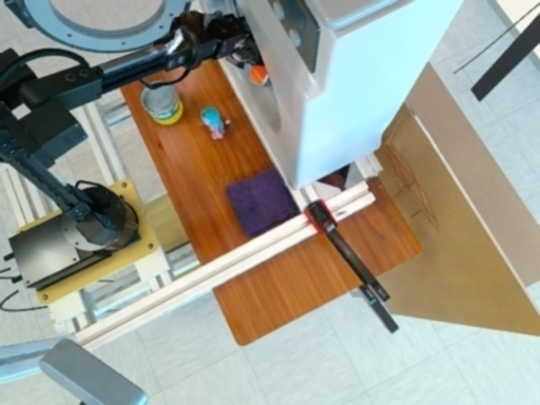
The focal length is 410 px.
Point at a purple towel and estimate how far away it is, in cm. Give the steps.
Pixel: (255, 207)
Endpoints: (236, 214), (286, 188)
Apparent size = sqrt((286 - 236)**2 + (214 - 188)**2) = 56 px
Real size ~ 10.3 cm
Distance = focal length * real size / apparent size = 410 * 10.3 / 56 = 75.4 cm
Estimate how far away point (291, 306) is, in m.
0.726
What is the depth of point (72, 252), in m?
0.659
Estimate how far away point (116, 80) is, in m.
0.422
